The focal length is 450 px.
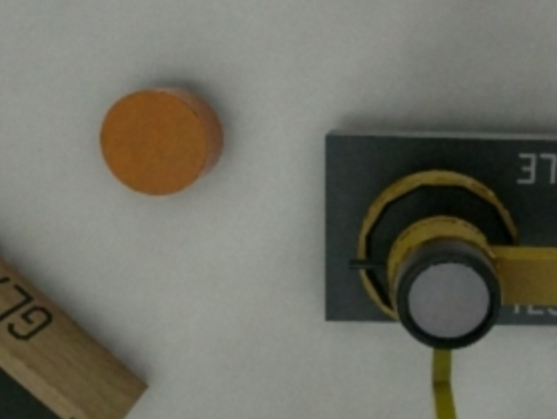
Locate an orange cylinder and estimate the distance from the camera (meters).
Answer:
(160, 144), 0.165 meters

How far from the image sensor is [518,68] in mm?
139

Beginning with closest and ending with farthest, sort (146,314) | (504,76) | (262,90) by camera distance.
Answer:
1. (504,76)
2. (262,90)
3. (146,314)

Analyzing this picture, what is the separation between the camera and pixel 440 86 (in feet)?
0.488

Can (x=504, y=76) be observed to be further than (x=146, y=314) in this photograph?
No

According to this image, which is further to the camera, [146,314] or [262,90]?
[146,314]

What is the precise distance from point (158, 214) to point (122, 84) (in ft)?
0.163

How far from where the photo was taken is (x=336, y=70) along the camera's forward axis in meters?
0.157

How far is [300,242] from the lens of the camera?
181 mm

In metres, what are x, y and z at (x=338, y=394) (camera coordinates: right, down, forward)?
(0.028, 0.072, 0.198)

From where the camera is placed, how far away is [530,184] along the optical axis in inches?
5.42

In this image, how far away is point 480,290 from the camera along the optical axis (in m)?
0.108

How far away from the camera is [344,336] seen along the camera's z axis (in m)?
0.189

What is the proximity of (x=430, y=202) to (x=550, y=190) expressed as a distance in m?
0.045

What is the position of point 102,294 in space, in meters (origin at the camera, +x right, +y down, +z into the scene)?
(-0.063, 0.029, 0.208)

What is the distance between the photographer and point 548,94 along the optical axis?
0.457ft

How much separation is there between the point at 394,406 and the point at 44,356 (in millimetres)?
129

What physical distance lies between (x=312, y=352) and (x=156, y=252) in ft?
0.236
